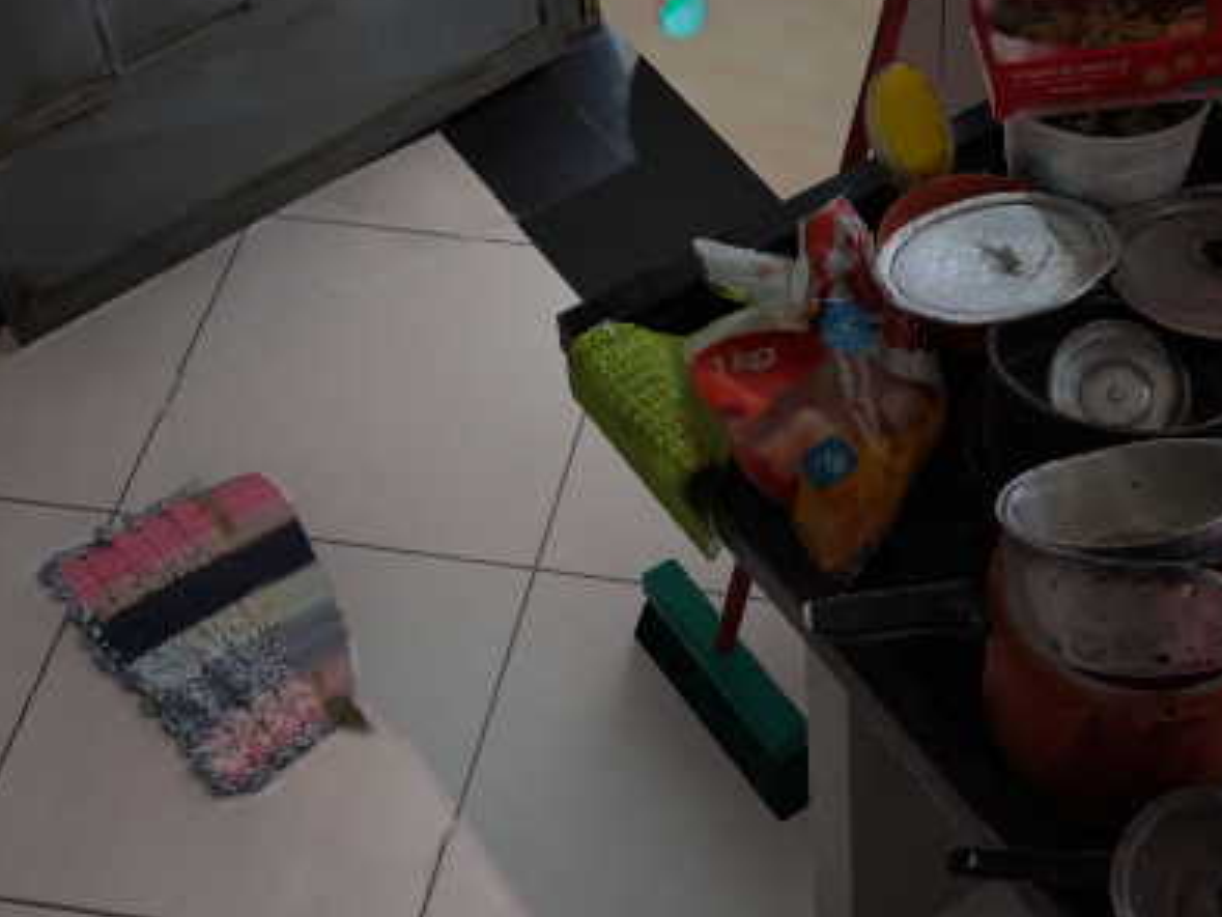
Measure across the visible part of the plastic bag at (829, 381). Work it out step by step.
Real size ≈ 16.6 cm
Edge pixels: (725, 437), (919, 335)
Size in pixels = √((919 - 725)² + (437 - 335)²) = 219 px
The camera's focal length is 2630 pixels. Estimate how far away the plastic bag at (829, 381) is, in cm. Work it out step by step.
Distance = focal length · real size / size in pixels = 2630 · 16.6 / 219 = 199.4 cm
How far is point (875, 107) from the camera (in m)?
2.26
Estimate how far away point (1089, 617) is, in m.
1.65
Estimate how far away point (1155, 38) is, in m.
2.08
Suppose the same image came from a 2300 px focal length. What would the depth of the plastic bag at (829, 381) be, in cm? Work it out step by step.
Distance = focal length · real size / size in pixels = 2300 · 16.6 / 219 = 174.3 cm
